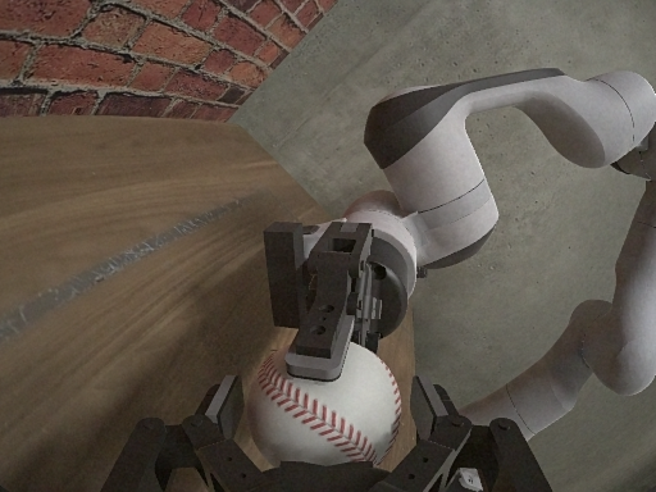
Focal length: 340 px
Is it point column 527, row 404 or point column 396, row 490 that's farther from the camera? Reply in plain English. Point column 527, row 404 is deeper.
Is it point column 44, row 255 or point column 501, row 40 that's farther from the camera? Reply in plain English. Point column 501, row 40 is deeper.
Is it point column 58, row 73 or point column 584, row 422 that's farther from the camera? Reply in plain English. Point column 584, row 422 is deeper.
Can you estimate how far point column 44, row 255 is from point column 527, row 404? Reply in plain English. ~65.7 cm
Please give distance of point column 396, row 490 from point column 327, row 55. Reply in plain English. It's about 96.8 cm.
